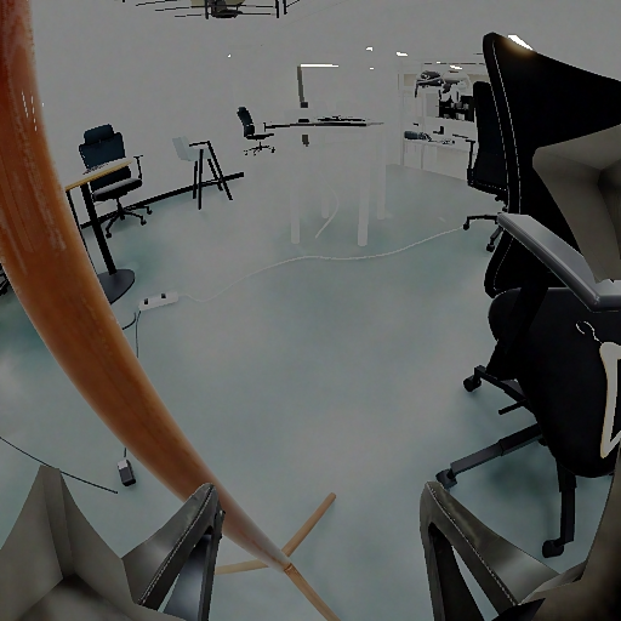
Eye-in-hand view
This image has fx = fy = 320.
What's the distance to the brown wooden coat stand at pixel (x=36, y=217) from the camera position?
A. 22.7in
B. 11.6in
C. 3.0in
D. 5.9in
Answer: C.
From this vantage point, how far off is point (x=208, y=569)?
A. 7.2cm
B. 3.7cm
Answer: A.
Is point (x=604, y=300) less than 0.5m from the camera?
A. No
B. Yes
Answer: B.
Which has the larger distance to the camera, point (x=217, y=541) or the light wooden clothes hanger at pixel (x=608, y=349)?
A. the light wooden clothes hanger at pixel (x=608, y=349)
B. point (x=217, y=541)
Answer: A.
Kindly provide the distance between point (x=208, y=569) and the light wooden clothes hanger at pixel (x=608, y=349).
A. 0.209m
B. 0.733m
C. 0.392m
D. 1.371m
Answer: B.
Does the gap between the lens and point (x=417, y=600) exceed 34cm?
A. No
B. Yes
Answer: B.
